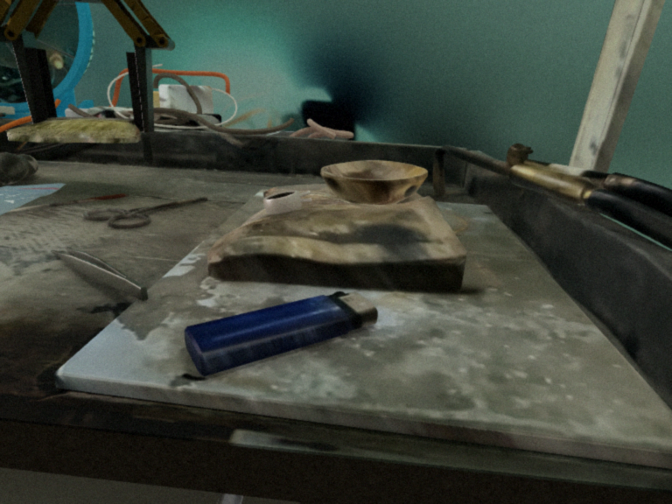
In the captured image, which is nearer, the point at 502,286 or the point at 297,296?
the point at 297,296

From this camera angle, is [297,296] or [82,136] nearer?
[297,296]

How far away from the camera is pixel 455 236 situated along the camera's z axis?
24.8 centimetres

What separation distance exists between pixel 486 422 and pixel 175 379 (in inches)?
4.27

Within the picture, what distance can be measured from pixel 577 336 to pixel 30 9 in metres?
0.458

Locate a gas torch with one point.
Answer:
(528, 176)

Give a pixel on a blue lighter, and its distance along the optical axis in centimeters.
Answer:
(306, 318), 18.4 centimeters

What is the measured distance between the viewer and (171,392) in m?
0.154

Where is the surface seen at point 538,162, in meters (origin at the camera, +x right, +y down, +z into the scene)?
(0.142, -0.063, 0.309)

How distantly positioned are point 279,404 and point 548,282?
184 millimetres

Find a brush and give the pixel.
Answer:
(85, 131)

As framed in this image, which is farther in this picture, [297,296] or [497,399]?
[297,296]

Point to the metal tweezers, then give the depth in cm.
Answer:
(94,268), 23.9 cm

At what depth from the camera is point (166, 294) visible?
220 mm

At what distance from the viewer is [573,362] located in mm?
182

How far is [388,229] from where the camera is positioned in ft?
0.816

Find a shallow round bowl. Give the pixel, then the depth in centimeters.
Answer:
[377, 191], 30.0 centimeters

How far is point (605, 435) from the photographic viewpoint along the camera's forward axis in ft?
0.469

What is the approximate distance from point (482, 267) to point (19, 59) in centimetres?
41.2

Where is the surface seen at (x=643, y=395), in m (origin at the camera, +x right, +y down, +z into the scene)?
(0.114, 0.053, 0.163)

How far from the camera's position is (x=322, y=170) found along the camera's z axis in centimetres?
31.8

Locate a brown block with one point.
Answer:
(350, 248)

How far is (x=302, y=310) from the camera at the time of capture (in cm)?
18.9
